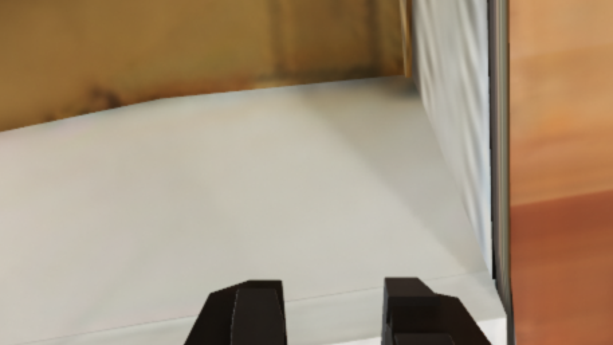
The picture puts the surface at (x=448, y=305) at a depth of 139 mm.
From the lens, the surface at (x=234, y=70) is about 285 mm away.
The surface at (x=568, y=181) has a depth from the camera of 191 mm.
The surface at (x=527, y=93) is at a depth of 179 mm.
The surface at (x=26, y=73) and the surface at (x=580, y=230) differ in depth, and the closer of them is the surface at (x=580, y=230).
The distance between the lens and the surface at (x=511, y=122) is 182 mm.
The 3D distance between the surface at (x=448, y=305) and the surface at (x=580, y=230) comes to 67 mm.
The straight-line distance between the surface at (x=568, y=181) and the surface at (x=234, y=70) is 118 mm.
